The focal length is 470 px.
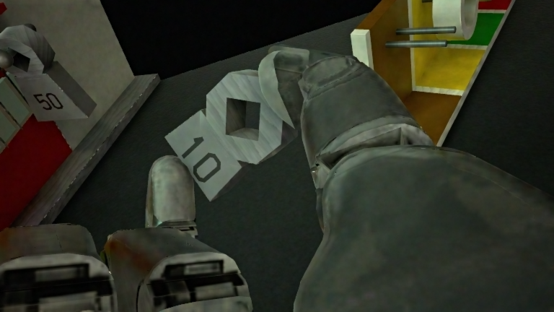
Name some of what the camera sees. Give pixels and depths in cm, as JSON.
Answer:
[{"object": "big weight", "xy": [55, 92], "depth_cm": 25.6}, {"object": "grey block", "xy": [212, 165], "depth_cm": 14.6}]

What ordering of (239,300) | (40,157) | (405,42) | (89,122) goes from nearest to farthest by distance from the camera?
(239,300), (405,42), (40,157), (89,122)

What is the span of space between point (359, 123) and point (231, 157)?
6.5 cm

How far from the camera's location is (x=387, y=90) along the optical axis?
0.092 metres

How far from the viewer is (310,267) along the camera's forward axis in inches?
2.39

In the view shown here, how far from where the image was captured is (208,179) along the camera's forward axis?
149 millimetres

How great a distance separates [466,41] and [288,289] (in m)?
0.225

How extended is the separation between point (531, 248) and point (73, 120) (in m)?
0.333

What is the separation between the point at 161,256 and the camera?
71mm

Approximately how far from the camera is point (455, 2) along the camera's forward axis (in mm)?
263

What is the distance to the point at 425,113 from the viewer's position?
0.902 ft

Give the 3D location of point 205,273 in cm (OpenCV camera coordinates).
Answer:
(-1.1, 1.8, 7.2)

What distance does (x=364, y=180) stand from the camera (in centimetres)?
7.0

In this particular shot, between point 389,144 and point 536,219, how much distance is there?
1.24 inches

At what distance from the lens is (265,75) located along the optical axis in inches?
4.62

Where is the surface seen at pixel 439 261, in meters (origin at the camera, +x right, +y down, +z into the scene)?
(0.017, 0.011, 0.050)

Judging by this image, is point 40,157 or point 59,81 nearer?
point 59,81

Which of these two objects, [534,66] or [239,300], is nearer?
[239,300]
